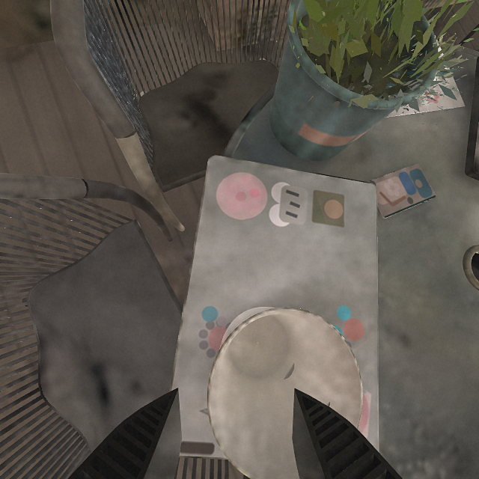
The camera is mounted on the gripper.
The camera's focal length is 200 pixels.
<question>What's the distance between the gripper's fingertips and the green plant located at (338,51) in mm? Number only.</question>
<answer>215</answer>
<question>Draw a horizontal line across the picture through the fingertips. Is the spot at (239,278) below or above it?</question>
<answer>above</answer>
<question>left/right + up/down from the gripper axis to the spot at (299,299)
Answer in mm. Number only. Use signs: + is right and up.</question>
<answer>[+66, -22]</answer>
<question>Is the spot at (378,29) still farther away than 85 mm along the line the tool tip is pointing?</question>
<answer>yes</answer>
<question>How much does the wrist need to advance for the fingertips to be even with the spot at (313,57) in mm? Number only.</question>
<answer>153</answer>
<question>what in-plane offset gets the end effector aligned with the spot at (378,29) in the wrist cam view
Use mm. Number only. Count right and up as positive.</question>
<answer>[+145, +260]</answer>
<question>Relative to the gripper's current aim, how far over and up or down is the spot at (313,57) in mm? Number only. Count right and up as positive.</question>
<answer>[+71, +219]</answer>
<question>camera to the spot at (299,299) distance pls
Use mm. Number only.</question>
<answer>222</answer>
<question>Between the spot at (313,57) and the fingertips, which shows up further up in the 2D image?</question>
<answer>the spot at (313,57)</answer>
